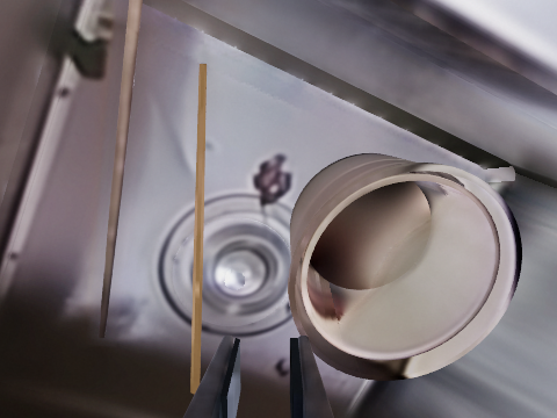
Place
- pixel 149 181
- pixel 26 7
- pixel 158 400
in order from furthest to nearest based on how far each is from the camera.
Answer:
pixel 158 400
pixel 149 181
pixel 26 7

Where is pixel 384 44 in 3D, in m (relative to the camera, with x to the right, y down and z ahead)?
(0.026, -0.040, 0.112)

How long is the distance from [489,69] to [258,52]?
0.647 feet

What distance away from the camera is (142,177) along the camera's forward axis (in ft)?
0.942

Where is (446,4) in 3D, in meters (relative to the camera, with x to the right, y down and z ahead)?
(0.028, -0.034, 0.076)

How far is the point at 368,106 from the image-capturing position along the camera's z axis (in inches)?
11.29

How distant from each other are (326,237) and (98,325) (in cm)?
17.0

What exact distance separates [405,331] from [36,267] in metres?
0.241

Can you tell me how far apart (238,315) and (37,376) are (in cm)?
14.9

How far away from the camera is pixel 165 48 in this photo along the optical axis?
0.864ft

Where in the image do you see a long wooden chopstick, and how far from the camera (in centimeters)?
(196,276), 30.5 centimeters

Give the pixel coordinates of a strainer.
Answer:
(230, 294)

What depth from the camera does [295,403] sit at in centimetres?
13.1

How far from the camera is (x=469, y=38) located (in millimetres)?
78

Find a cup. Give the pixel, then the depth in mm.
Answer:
(326, 182), 265 mm

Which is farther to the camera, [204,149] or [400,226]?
[400,226]

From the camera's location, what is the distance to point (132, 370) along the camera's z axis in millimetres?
335

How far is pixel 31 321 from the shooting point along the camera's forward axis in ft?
1.019

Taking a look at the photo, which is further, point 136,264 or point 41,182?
point 136,264

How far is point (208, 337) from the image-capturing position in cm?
33.4
